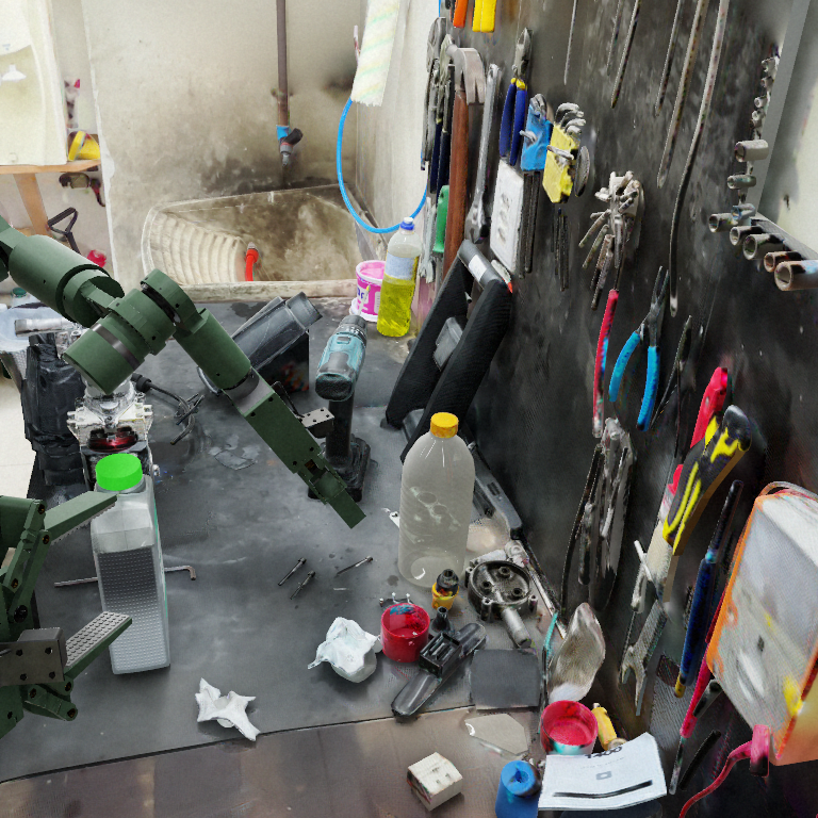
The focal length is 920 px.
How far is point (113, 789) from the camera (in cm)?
84.1
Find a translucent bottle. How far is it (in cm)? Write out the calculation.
Position in the image: (436, 475)
Edges: (400, 505), (470, 513)
Size in the image = √((470 - 400)² + (513 - 505)²) = 70 px
Actual size ≈ 8.0 cm
Depth = focal length × actual size / size in the image = 920 × 8.0 / 70 = 105.1 cm
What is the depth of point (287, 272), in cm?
226.0
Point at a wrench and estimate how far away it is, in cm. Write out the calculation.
Position in the image: (480, 225)
Edges: (477, 243), (488, 72)
Size in the image = √((488 - 477)² + (243 - 72)²) = 171 px
Actual size ≈ 21.4 cm
Depth = focal length × actual size / size in the image = 920 × 21.4 / 171 = 115.1 cm
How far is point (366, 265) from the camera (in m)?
1.695
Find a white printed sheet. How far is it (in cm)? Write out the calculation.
Position in the image: (596, 776)
Edges: (541, 791), (662, 764)
Size in the image = √((662 - 541)² + (791 - 764)²) = 124 px
Actual size ≈ 10.6 cm
Depth = focal length × actual size / size in the image = 920 × 10.6 / 124 = 78.6 cm
